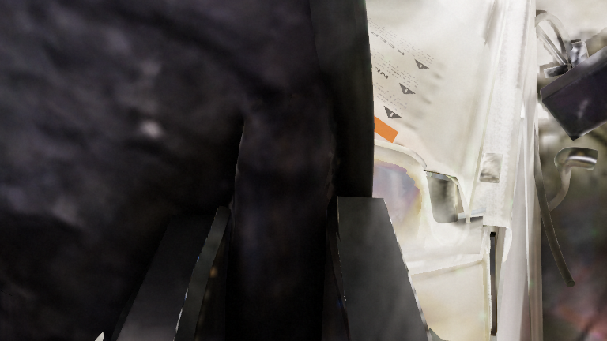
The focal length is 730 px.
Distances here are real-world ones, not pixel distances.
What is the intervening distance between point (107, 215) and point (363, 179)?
0.095 ft

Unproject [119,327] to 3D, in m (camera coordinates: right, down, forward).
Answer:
(-0.015, 0.013, 0.061)

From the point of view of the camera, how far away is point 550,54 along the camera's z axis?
1.066 m

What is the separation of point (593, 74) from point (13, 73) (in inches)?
37.22

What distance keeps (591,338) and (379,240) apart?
1336 mm

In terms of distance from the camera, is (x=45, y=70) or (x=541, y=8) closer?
(x=45, y=70)

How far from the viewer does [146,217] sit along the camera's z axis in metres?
0.077

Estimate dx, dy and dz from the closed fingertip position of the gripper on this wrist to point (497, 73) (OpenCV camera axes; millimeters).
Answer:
(121, -72, 355)

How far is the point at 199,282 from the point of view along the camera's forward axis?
0.062 m

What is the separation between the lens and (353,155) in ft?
0.271

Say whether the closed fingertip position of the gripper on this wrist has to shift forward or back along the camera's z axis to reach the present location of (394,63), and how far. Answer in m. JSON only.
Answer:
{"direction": "forward", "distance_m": 0.274}

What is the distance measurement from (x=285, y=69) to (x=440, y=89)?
0.292m

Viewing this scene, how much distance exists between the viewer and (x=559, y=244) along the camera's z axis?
3.963ft

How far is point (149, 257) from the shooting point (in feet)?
0.261

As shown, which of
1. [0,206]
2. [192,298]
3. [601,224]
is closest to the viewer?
[192,298]

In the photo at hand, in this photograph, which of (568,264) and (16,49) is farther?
(568,264)

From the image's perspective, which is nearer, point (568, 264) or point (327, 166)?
point (327, 166)

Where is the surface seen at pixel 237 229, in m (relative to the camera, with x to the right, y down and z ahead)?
(-0.006, 0.006, 0.071)

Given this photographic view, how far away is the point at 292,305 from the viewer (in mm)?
73

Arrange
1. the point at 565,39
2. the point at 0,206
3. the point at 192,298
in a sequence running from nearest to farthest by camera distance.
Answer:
the point at 192,298, the point at 0,206, the point at 565,39

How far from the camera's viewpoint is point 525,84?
0.739 meters

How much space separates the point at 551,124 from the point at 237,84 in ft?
3.653

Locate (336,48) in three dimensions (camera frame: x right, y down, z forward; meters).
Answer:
(0.004, -0.013, 0.078)

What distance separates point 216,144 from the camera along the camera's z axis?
75 millimetres

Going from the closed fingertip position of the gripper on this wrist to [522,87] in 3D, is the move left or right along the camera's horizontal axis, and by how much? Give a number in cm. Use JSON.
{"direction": "right", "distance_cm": 13.0}

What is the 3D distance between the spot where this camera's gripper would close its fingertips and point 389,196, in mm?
197
